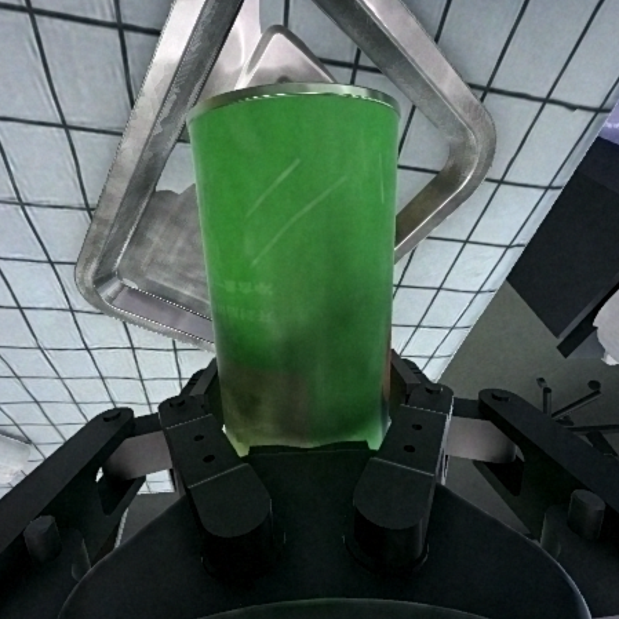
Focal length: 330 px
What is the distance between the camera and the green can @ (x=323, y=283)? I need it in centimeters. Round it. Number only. 9
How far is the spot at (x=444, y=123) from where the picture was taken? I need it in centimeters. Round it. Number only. 19
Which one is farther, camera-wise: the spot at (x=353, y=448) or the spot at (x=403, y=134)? spot at (x=403, y=134)
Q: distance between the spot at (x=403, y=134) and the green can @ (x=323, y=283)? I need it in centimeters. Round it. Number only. 15
